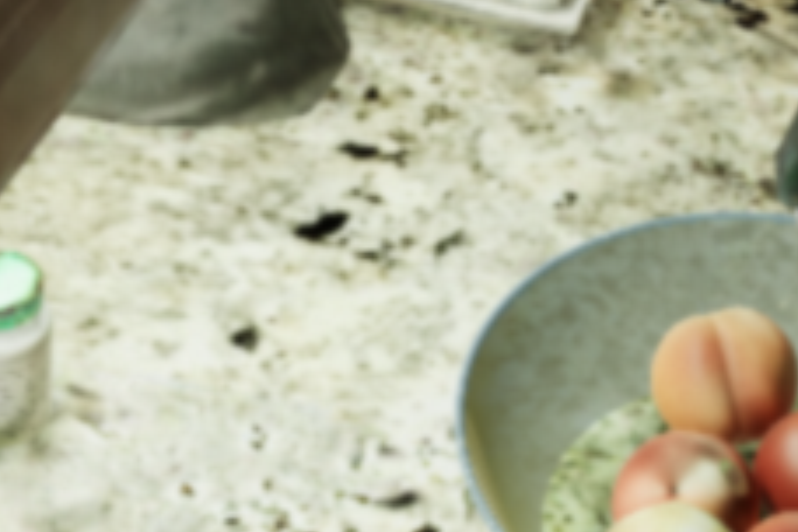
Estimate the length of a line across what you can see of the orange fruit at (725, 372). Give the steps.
Real size ≈ 6.7 cm
Endpoints: (658, 353), (797, 394)
Size in the image = sqrt((797 - 658)^2 + (394 - 353)^2) = 145 px
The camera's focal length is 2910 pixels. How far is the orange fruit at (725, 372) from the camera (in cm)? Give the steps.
Depth = focal length * real size / size in the image = 2910 * 6.7 / 145 = 134.5 cm
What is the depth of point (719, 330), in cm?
133.8
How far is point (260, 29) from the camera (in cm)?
158.4
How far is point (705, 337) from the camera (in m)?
1.335
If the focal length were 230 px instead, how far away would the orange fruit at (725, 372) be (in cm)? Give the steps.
Depth = focal length * real size / size in the image = 230 * 6.7 / 145 = 10.6 cm
